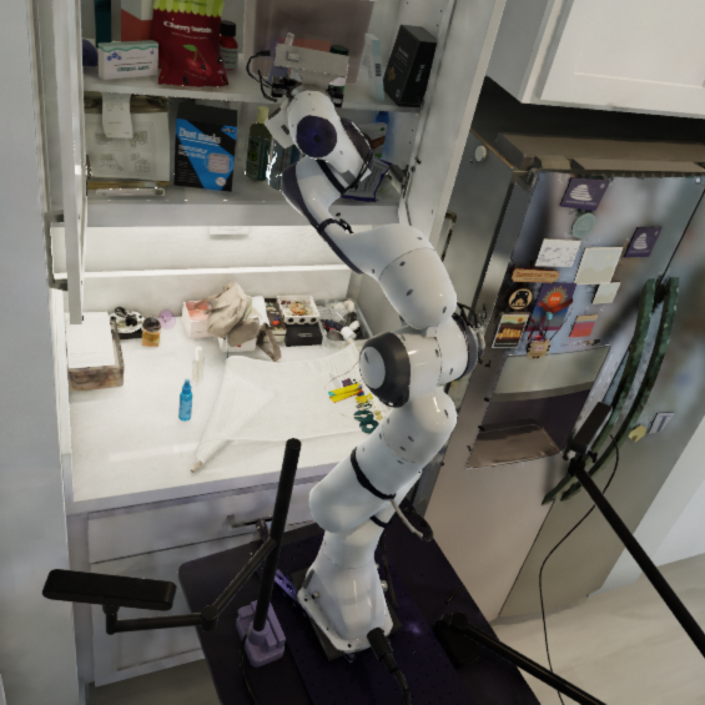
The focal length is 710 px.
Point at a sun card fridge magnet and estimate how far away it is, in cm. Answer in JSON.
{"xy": [553, 313], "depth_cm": 157.8}
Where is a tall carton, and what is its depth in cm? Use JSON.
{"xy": [132, 6], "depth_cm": 142.7}
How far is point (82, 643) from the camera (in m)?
1.878
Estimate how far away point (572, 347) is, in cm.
168.0
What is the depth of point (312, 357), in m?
2.082
